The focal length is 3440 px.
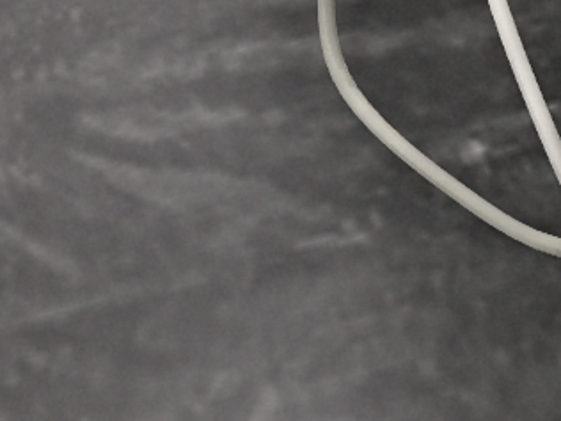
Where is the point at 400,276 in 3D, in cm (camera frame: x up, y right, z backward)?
(-1.7, 3.1, -87.7)

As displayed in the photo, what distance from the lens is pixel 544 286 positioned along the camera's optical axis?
864mm

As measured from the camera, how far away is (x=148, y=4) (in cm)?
98.1

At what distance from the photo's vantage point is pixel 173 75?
3.132ft

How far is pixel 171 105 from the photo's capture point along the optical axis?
94.5cm

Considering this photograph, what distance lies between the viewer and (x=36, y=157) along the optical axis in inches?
36.97

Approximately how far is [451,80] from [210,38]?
7.5cm

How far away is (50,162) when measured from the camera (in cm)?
93.6

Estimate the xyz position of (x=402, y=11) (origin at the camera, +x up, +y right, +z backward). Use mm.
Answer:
(55, 34, -957)

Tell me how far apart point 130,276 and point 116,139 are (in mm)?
56

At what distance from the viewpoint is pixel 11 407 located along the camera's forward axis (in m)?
0.867

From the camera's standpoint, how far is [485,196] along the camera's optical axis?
89.3cm

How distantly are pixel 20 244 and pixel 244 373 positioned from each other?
0.281 feet

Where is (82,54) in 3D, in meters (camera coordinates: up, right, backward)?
(0.044, -0.055, -0.969)

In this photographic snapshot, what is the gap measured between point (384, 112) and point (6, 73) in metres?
0.114

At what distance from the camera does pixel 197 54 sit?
96.0cm
